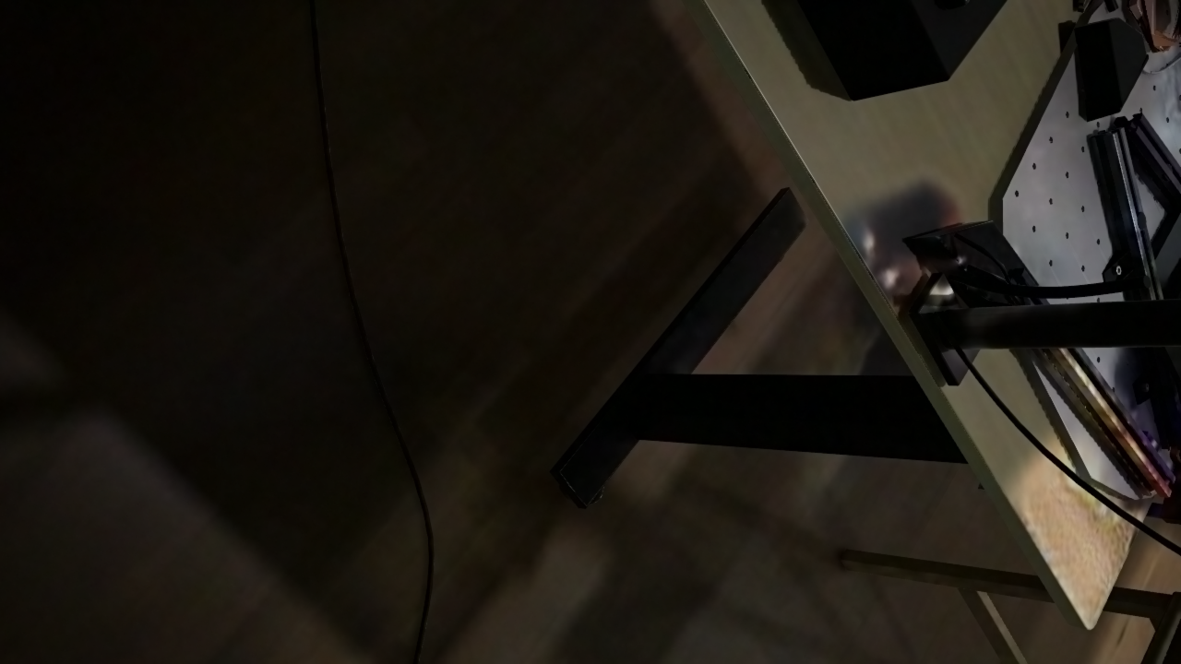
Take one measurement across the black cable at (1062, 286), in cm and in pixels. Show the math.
Actual span: about 14.2 cm
Edges: (971, 286), (1149, 287)
Span in the image = sqrt((1149 - 971)^2 + (287 - 286)^2) = 178 px
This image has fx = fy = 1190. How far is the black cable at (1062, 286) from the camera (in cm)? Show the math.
Depth = focal length * actual span / span in the image = 1190 * 14.2 / 178 = 94.9 cm
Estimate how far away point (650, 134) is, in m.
1.93
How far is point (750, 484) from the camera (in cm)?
205.6
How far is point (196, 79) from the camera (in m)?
1.48
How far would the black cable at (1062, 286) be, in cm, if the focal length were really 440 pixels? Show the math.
Depth = focal length * actual span / span in the image = 440 * 14.2 / 178 = 35.1 cm
